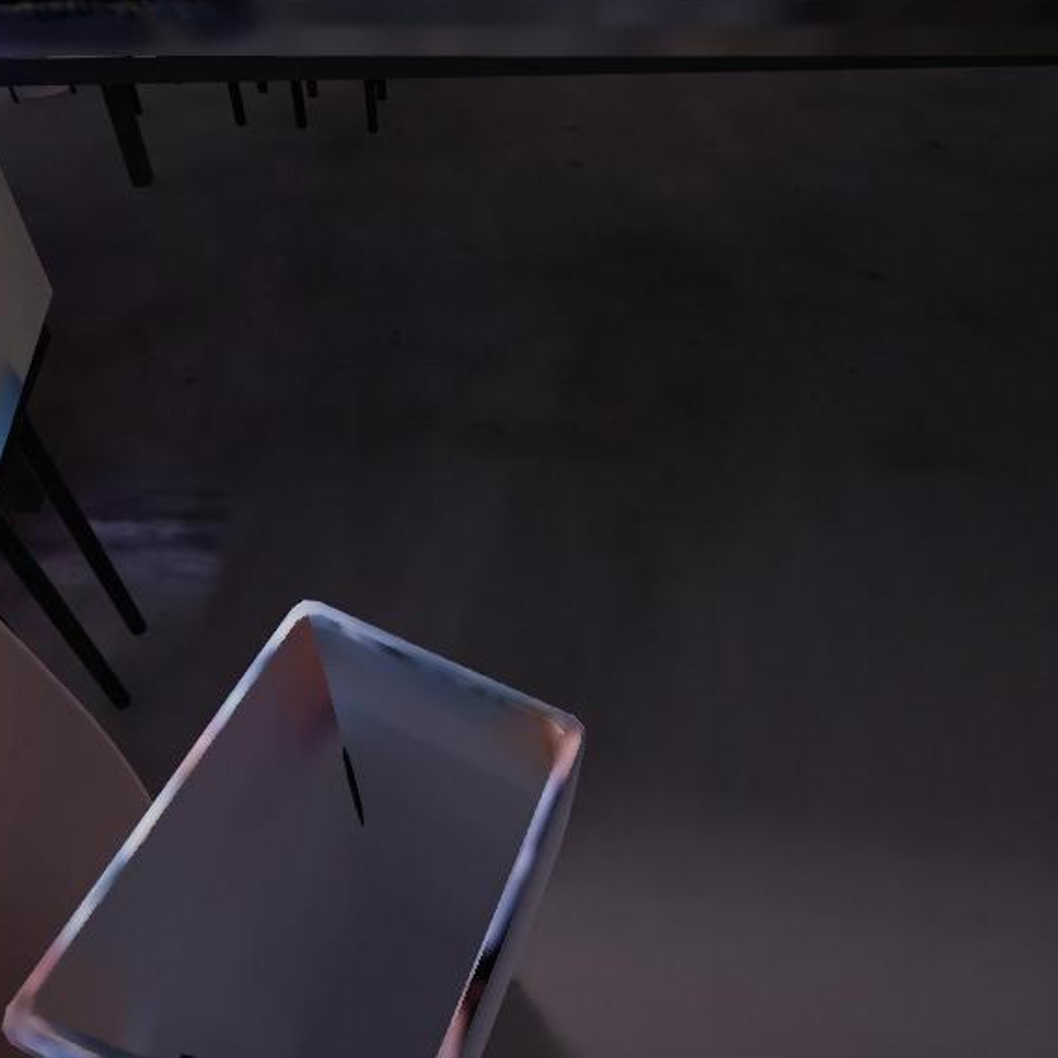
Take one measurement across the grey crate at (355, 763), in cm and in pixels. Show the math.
True size ~ 20.2 cm
Edge pixels: (145, 814), (510, 978)
Size in pixels = sqrt((510 - 145)**2 + (978 - 814)**2) = 400 px
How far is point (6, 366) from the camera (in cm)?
76.0
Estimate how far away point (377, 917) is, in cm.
103.0
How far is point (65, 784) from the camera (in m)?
0.69
